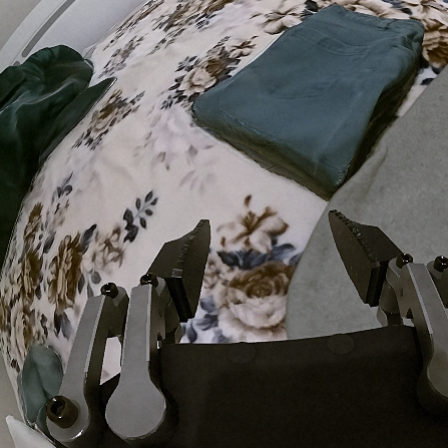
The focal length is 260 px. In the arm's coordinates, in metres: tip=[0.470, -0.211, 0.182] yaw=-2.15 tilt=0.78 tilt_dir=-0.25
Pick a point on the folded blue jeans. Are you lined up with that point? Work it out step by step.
Folded blue jeans: pixel (348, 58)
Going straight down, the gripper lands at: (305, 255)
Error right in the image ≈ 0.101 m
Error up in the image ≈ 0.240 m
Image right, in the arm's axes = (cos(yaw), sin(yaw)) = (cos(-2.15), sin(-2.15)) = (-0.547, -0.837)
Image up, in the arm's axes = (-sin(yaw), cos(yaw)) = (0.837, -0.547)
Move = error right × image right + error up × image up = 0.101 × (-0.547, -0.837) + 0.240 × (0.837, -0.547) = (0.146, -0.216) m
Target = tip + move = (0.470, -0.211) + (0.146, -0.216) = (0.616, -0.427) m
Length of the move = √(0.146² + (-0.216)²) = 0.261 m
Lined up (within 0.02 m)? 0.261 ≥ 0.02, so no
